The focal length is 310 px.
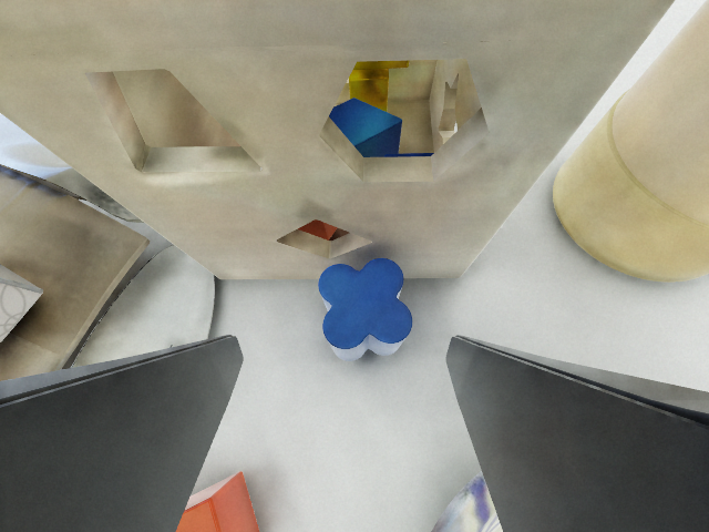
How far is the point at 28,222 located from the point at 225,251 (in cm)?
8.3

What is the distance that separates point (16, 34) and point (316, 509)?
171 millimetres

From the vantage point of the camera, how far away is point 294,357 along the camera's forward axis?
15.7 centimetres

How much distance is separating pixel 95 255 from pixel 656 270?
0.871ft

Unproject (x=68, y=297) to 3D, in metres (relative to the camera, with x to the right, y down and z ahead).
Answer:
(-0.123, 0.014, 0.132)

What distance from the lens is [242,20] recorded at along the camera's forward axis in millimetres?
53

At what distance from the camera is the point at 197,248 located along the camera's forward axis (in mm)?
138

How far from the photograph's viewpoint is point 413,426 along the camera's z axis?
14.2 centimetres

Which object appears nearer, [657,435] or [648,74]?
[657,435]

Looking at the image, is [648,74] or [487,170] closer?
[487,170]

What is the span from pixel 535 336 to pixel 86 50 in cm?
18.9

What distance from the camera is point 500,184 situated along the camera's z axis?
92mm

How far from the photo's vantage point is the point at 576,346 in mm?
153

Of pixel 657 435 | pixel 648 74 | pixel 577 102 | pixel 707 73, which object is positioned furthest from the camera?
pixel 648 74

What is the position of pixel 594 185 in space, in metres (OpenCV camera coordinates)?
(0.117, -0.039, 0.149)

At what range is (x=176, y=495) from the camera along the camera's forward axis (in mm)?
65

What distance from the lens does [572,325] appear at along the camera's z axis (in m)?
0.16

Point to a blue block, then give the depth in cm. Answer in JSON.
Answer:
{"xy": [372, 306], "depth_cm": 12.4}
